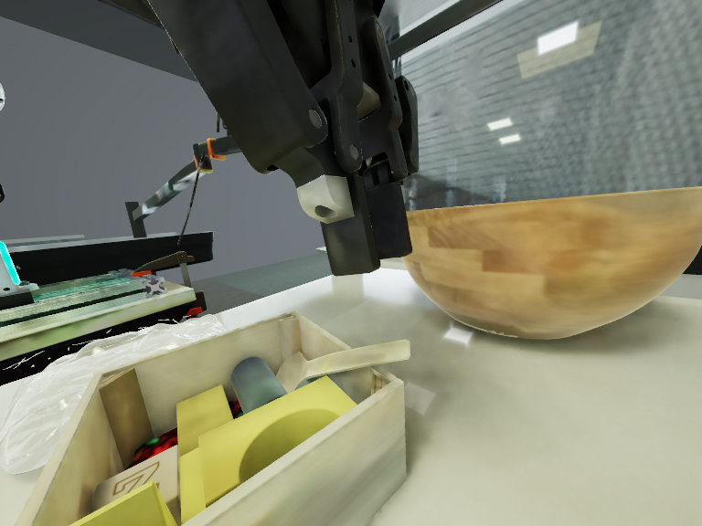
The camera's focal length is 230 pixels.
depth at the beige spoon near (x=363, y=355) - 13 centimetres.
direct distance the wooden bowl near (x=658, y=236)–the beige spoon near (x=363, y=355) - 23 centimetres.
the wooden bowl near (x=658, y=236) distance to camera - 17 centimetres.
